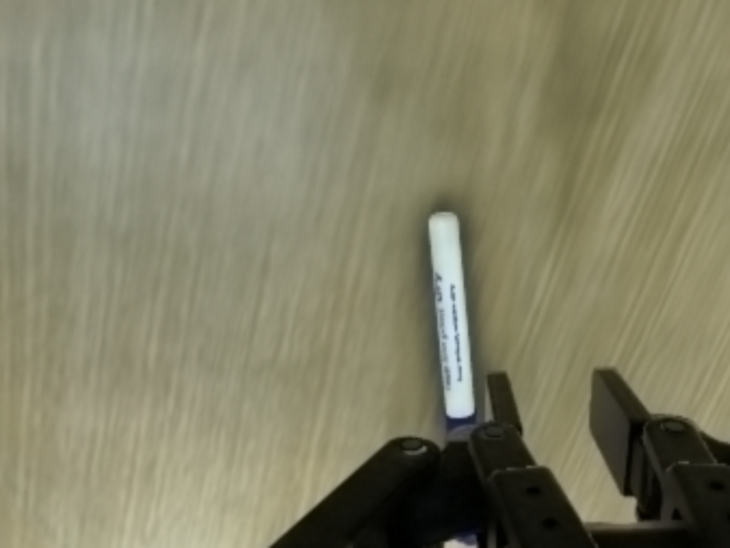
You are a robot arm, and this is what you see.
* **sensor-to-marker at (455, 362) distance:** 20 cm
* **lens-to-surface at (395, 304) distance:** 21 cm
* **depth excess of the surface at (479, 289) over the surface at (512, 429):** 8 cm
* **viewer distance to the surface at (525, 217):** 20 cm
* **estimated 3D distance, the marker at (455, 362) to the surface at (479, 289):** 3 cm
